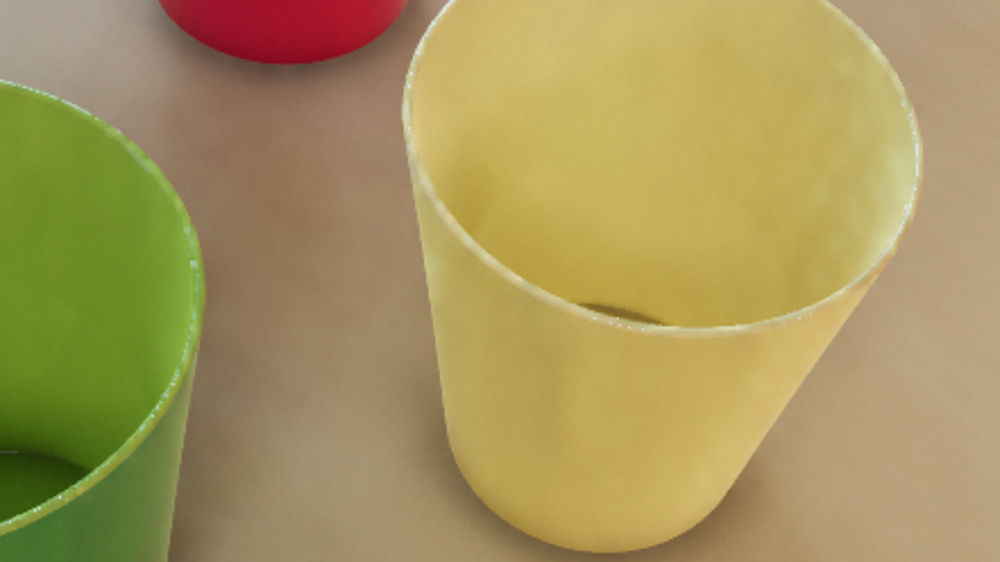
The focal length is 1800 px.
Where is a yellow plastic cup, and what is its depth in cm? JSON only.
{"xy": [753, 143], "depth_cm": 29.7}
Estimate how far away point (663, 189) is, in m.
0.312
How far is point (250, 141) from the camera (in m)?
0.349
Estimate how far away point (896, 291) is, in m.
0.350
